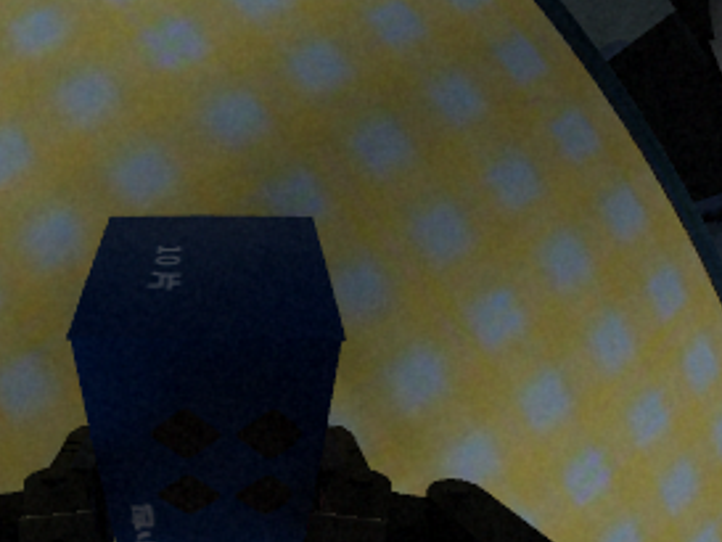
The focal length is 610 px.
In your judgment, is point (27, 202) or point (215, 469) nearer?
point (215, 469)

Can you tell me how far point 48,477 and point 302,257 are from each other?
0.216 feet

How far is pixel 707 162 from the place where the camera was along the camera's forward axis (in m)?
0.453

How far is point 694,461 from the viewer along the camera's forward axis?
355mm

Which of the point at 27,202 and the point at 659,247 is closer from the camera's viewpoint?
the point at 27,202

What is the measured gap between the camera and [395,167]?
328mm

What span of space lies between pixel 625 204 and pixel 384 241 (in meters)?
0.162

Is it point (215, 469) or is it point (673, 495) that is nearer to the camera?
point (215, 469)

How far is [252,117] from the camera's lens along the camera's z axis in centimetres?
31.4

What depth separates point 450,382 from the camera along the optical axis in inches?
12.59

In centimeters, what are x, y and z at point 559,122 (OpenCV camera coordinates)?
(12.3, -9.1, 35.8)

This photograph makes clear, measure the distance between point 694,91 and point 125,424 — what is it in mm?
479

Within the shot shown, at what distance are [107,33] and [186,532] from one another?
0.283 meters

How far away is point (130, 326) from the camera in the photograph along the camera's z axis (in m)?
0.095

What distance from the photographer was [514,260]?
1.107 feet

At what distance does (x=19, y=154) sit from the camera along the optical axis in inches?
11.15

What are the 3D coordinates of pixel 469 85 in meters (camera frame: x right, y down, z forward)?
(0.066, -0.107, 0.346)
